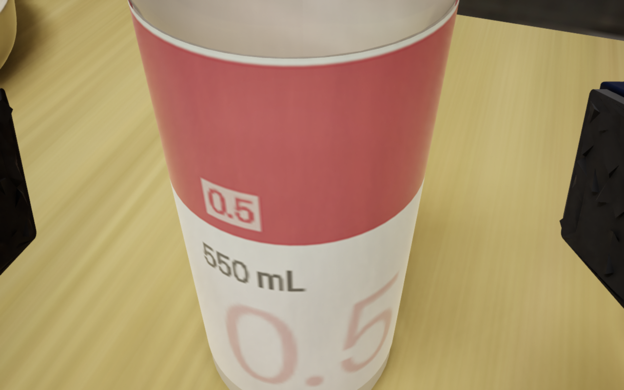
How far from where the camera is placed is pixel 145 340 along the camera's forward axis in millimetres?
195

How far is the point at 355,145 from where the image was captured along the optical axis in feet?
0.314

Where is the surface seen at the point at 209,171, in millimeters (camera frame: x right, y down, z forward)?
(-19, -4, 103)

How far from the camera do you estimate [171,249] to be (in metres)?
0.224

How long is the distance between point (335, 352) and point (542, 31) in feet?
0.957

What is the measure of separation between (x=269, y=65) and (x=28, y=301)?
0.169 m

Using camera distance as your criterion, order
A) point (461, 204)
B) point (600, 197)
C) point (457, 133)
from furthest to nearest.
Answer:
point (457, 133) → point (461, 204) → point (600, 197)

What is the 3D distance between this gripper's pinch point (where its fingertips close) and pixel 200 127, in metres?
0.020

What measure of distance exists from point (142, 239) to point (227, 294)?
110mm

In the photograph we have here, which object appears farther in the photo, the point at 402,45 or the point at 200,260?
the point at 200,260

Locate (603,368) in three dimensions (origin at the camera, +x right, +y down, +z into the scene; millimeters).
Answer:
(98, 59, 188)

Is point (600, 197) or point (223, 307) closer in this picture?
point (600, 197)

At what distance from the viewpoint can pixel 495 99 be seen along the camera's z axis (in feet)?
0.987

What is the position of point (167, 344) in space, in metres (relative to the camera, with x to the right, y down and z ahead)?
(-0.050, 0.052, 0.194)

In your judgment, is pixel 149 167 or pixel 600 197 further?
pixel 149 167

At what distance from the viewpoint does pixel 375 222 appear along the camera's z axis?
0.371ft

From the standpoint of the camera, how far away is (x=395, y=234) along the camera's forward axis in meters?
0.122

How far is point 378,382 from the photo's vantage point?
7.24 inches

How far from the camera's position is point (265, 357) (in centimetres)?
14.4

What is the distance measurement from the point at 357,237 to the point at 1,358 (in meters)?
0.146

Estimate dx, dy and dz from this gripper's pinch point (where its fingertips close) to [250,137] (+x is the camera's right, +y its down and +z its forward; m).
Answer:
(-0.008, -0.005, 0.004)

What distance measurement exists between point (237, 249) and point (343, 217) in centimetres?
2.4

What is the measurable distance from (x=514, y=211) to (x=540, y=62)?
5.14 inches

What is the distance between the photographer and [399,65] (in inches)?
3.49

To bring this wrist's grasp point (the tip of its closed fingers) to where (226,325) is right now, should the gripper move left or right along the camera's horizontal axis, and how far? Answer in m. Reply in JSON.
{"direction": "left", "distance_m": 0.020}

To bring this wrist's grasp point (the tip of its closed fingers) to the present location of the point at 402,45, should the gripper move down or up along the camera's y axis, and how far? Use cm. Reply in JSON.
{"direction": "up", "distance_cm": 1.8}

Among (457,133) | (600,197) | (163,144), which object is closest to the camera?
(600,197)
